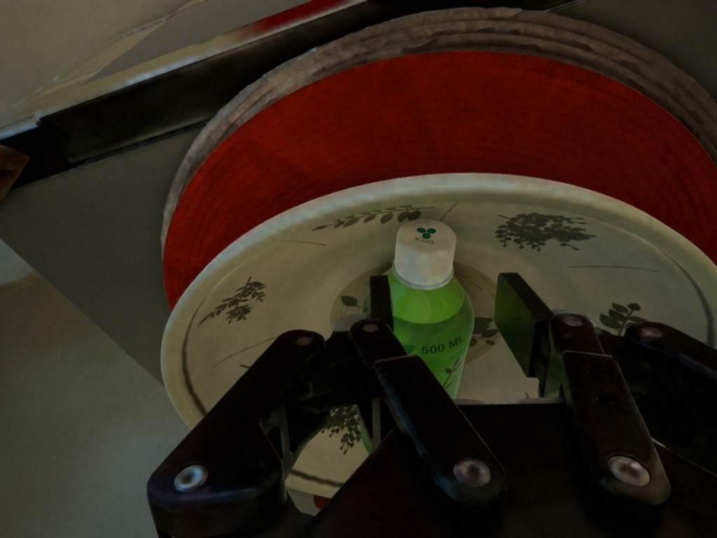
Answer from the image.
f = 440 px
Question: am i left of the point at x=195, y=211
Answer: No.

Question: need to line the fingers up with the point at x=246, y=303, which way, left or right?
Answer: Compared with the jaws, the point at x=246, y=303 is off to the left.

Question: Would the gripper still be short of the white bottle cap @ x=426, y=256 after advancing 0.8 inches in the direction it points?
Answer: Yes.

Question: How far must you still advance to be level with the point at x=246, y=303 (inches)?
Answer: Looking down the gripper's axis, the fingertips are behind the point at x=246, y=303 by 4 inches.

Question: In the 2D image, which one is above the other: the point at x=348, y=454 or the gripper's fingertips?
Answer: The gripper's fingertips appear above the point at x=348, y=454 in the 2D image.

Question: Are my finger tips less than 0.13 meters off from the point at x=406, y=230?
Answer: Yes.

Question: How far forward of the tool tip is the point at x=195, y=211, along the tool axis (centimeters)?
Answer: Only counting the approach direction, the point at x=195, y=211 is forward of the fingertip plane by 9 centimeters.

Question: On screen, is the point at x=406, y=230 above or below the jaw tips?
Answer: In the photo, the point at x=406, y=230 is above the jaw tips.

